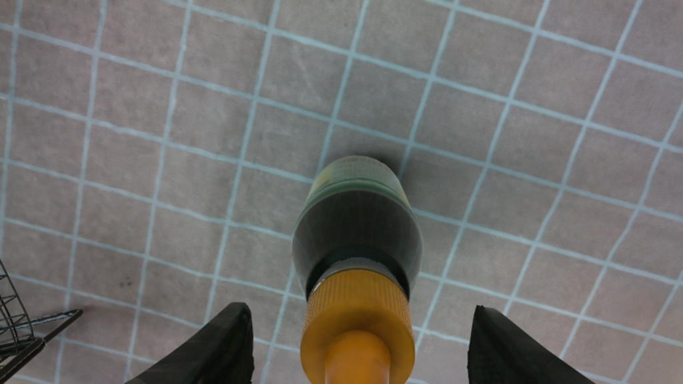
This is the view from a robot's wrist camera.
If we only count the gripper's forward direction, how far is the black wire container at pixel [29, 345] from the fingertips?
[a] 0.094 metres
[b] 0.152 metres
a

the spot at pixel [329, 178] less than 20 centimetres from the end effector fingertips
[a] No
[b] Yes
b

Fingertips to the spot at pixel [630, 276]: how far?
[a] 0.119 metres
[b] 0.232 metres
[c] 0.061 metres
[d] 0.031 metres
b

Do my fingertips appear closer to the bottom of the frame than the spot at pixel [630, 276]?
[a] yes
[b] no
a

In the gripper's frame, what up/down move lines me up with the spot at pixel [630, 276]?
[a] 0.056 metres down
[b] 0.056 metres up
a

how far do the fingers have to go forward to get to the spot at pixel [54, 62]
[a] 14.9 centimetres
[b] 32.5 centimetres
a

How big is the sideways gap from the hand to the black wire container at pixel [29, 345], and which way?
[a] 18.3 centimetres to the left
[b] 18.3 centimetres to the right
a

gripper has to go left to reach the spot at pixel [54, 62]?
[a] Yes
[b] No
a

